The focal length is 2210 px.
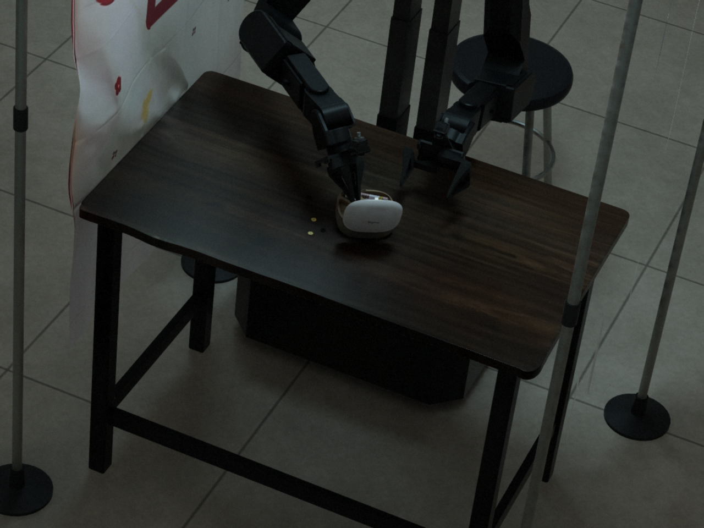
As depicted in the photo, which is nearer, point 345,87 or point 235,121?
point 235,121

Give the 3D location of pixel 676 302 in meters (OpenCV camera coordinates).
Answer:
(0.829, 0.099, 5.659)

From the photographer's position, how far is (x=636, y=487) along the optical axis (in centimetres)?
509.7

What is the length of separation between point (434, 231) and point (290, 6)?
60.2 cm

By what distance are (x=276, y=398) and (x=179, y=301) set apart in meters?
0.415

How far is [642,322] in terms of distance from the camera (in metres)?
5.582

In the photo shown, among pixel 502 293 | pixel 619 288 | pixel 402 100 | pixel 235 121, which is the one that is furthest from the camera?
pixel 619 288

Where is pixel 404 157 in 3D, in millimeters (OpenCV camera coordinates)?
(108, -220, 4540)

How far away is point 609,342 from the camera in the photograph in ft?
18.060

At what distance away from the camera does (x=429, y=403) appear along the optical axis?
5.203 m

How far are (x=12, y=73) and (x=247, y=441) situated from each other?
160.2 centimetres

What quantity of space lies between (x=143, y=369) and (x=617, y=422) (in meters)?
1.139

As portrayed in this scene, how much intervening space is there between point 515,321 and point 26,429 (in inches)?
51.25

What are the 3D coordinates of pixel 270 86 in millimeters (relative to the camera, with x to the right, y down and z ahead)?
(-230, -503, 6259)

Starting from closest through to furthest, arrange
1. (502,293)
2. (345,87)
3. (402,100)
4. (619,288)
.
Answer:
1. (502,293)
2. (402,100)
3. (619,288)
4. (345,87)

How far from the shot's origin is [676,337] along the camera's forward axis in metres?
5.545

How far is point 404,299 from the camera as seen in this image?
4358 millimetres

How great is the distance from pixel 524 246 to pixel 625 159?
168.2 centimetres

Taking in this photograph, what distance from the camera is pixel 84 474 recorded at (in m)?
4.946

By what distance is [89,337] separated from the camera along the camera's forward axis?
209.43 inches

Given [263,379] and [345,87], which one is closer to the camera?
[263,379]

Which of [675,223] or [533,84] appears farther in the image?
[675,223]

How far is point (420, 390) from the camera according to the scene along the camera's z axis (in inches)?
204.40
